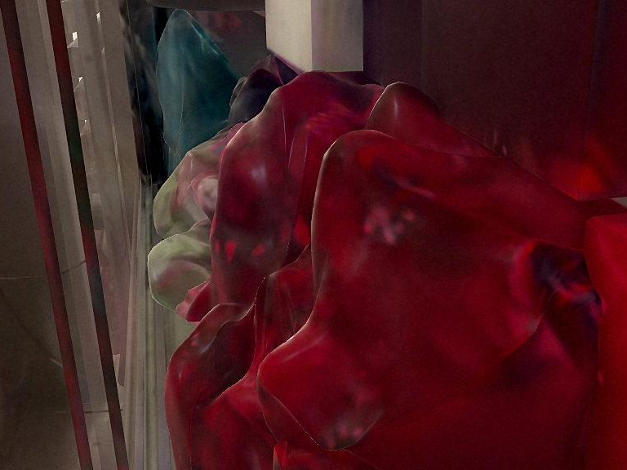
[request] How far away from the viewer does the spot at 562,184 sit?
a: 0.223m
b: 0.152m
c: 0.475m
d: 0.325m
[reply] a
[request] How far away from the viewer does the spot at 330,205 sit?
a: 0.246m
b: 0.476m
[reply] a
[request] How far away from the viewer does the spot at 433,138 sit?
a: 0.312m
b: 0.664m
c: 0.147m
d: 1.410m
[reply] a
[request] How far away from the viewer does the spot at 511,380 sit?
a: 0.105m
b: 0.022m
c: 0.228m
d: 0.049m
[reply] c
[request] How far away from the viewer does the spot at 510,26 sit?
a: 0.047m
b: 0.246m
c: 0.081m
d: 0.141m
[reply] b
